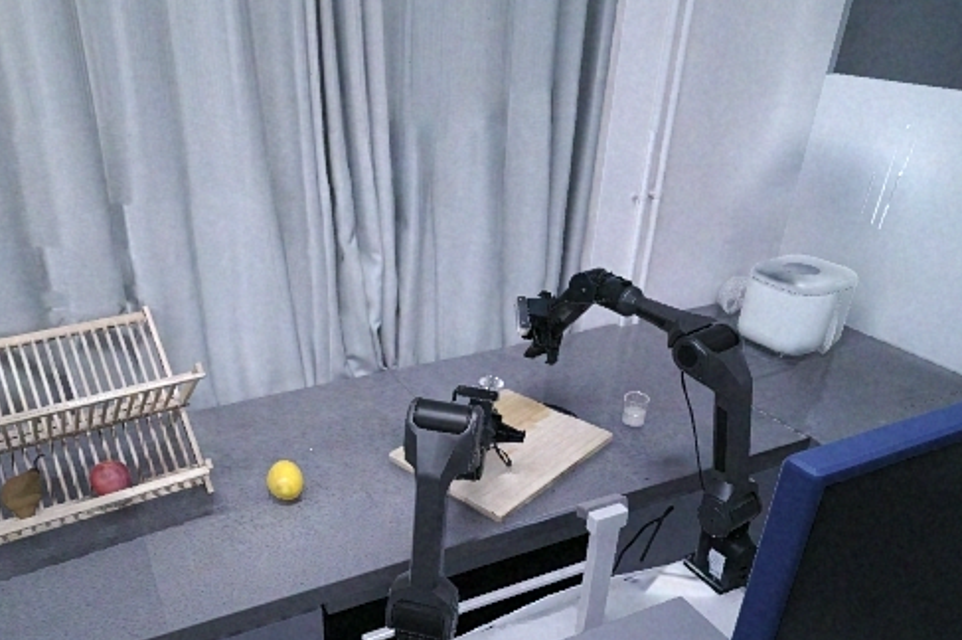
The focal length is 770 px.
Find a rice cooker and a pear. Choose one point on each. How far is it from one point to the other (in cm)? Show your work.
Rice cooker: at (785, 295), depth ≈ 183.9 cm
Pear: at (12, 496), depth ≈ 127.8 cm
Offset in the image plane ≈ 162.5 cm
Depth offset = 183.9 − 127.8 = 56.1 cm
Total distance = √(offset in the image plane² + depth offset²) = √(162.5² + 56.1²) = 171.9 cm
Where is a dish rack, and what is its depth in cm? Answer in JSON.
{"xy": [26, 435], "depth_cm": 133.6}
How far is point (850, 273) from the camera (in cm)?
185.5
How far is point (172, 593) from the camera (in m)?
1.211
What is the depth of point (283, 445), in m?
1.575
